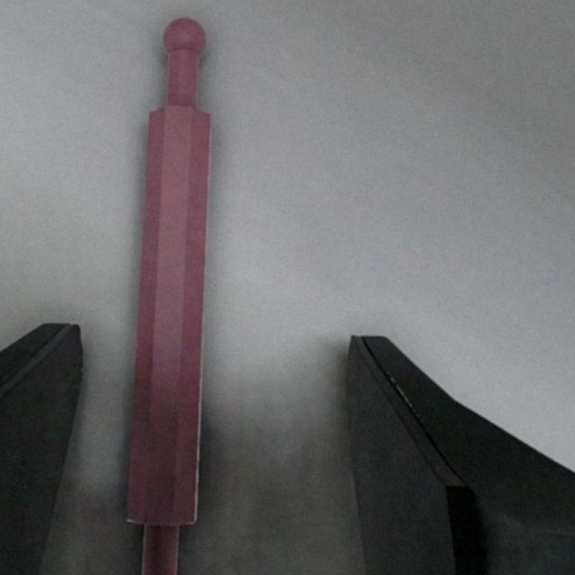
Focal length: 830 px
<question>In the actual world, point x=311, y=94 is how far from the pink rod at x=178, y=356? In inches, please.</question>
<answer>Looks like 2.4in.</answer>
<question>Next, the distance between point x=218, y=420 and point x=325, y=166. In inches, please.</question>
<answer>2.1in or so.</answer>
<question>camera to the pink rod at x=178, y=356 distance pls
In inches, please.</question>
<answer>The camera is 5.9in from the pink rod at x=178, y=356.</answer>
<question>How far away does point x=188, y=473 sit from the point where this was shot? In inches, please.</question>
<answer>I'd say 5.8in.</answer>
